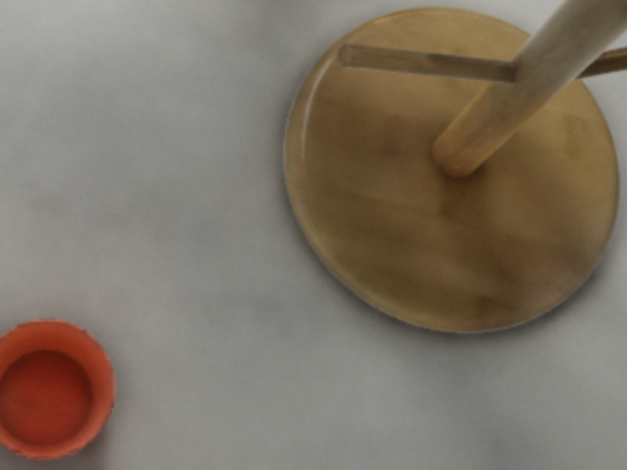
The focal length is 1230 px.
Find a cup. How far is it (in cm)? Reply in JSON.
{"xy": [52, 389], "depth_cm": 55.6}
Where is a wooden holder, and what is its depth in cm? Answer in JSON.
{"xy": [487, 185], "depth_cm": 59.4}
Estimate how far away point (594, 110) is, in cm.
61.3
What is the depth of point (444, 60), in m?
0.469
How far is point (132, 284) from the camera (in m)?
0.577
